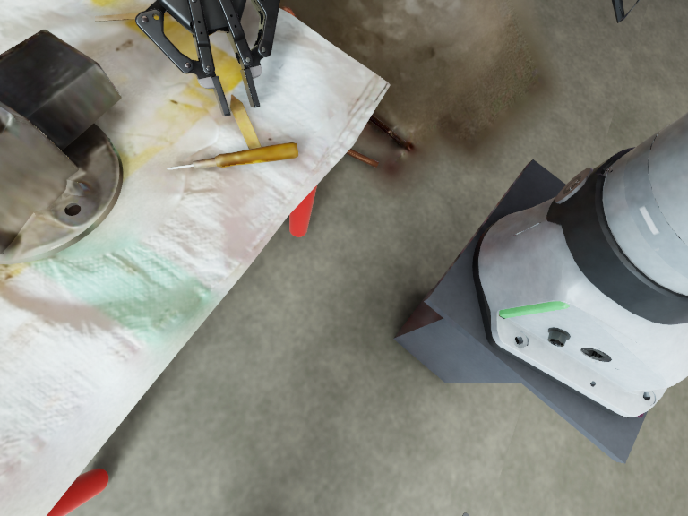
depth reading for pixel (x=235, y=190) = 38.7 cm.
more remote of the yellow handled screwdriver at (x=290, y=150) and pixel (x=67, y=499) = Pixel (x=67, y=499).
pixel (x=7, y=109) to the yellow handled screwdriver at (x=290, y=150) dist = 22.5 cm.
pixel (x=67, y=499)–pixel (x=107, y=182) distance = 40.5 cm.
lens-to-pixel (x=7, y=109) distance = 27.4 cm.
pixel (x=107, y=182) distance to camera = 35.8 cm.
